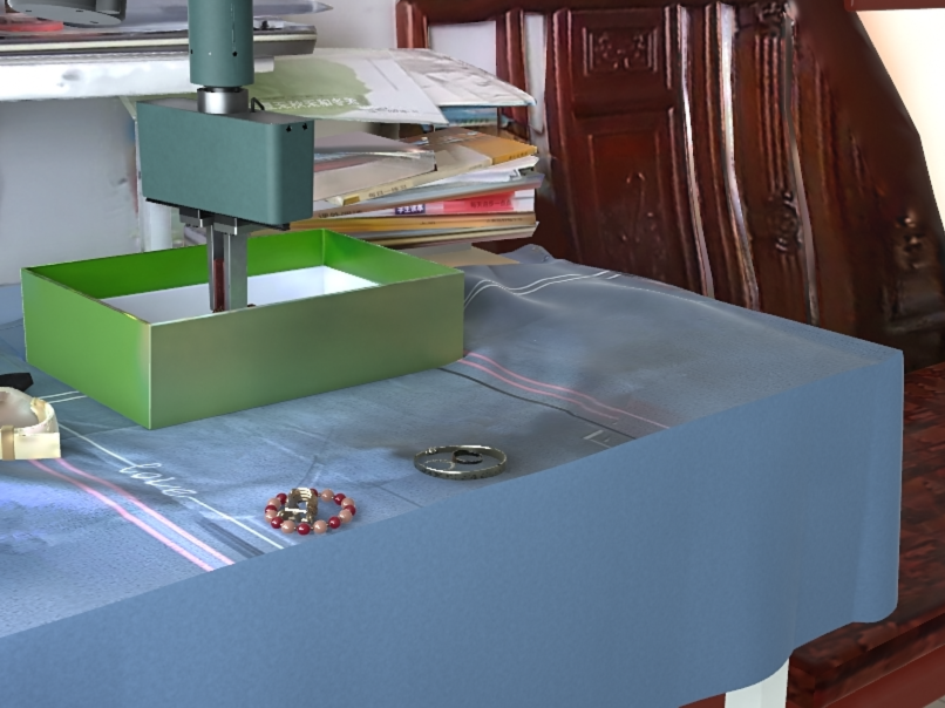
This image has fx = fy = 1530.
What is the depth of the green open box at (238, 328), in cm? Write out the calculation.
Actual span ≈ 34.2 cm
Edges: (26, 356), (464, 299)
Span in the image = √((464 - 26)² + (356 - 299)²) = 442 px
Depth = focal length × actual span / span in the image = 1530 × 34.2 / 442 = 118.4 cm
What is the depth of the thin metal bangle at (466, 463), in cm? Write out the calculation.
Actual span ≈ 6.1 cm
Edges: (412, 463), (506, 463)
Span in the image = 506 - 412 = 94 px
Depth = focal length × actual span / span in the image = 1530 × 6.1 / 94 = 99.3 cm
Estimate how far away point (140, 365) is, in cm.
106.6
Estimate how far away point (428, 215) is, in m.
1.490
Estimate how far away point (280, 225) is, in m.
1.114
